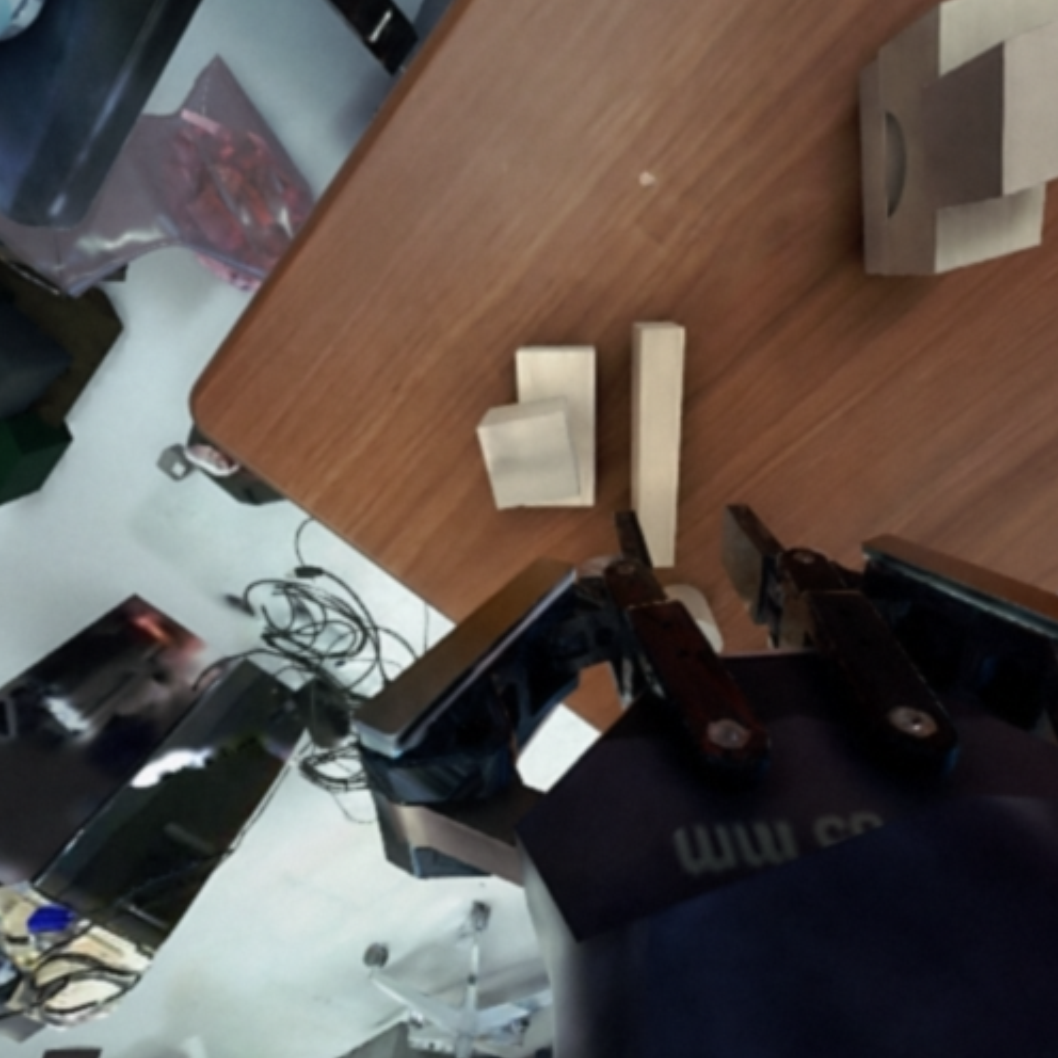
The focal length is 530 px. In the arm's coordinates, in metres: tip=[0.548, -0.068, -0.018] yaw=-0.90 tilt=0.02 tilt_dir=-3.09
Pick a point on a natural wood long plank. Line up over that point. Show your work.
Natural wood long plank: pixel (658, 493)
Where the gripper would land: (662, 500)
Gap right in the image: about -0.002 m
Gap up in the image: about 0.003 m
Image right, in the arm's axes = (cos(yaw), sin(yaw)) = (cos(-0.90), sin(-0.90)) = (0.622, -0.783)
Image up, in the arm's axes = (-sin(yaw), cos(yaw)) = (0.783, 0.622)
Move = gap right * image right + gap up * image up = -0.002 * (0.622, -0.783) + 0.003 * (0.783, 0.622) = (0.001, 0.003) m
Target = tip + move = (0.548, -0.068) + (0.001, 0.003) = (0.549, -0.065) m
Length of the move = sqrt(0.001^2 + 0.003^2) = 0.003 m
Lined up to begin with (within 0.02 m)? 0.003 < 0.02, so yes
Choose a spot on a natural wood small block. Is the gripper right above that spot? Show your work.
Natural wood small block: pixel (517, 449)
Where the gripper would land: (662, 500)
Gap right in the image: about -0.050 m
Gap up in the image: about 0.027 m
Image right, in the arm's axes = (cos(yaw), sin(yaw)) = (cos(-0.90), sin(-0.90)) = (0.622, -0.783)
Image up, in the arm's axes = (-sin(yaw), cos(yaw)) = (0.783, 0.622)
Move = gap right * image right + gap up * image up = -0.050 * (0.622, -0.783) + 0.027 * (0.783, 0.622) = (-0.010, 0.056) m
Target = tip + move = (0.548, -0.068) + (-0.010, 0.056) = (0.538, -0.012) m
Length of the move = sqrt((-0.010)^2 + 0.056^2) = 0.057 m
Lined up (within 0.02 m)? 0.057 >= 0.02, so no
